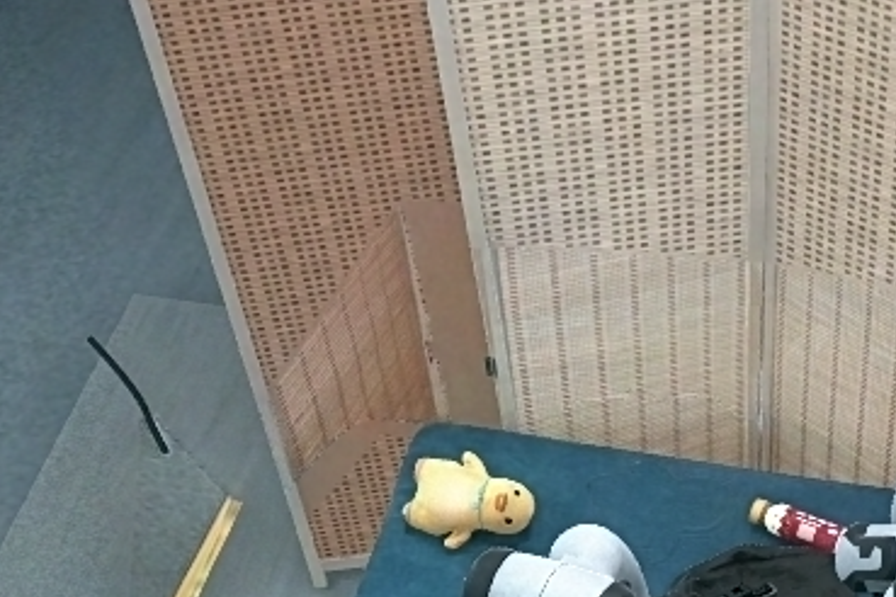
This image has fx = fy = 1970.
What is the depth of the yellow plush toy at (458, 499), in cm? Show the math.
Physical size: about 19.4 cm
Edges: (415, 473), (515, 533)
Size in the image = sqrt((515 - 415)^2 + (533 - 473)^2) = 117 px
Distance = focal length * physical size / size in the image = 1970 * 19.4 / 117 = 326.6 cm
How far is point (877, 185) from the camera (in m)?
2.94
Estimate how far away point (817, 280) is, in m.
3.16
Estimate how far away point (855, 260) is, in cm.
307.6
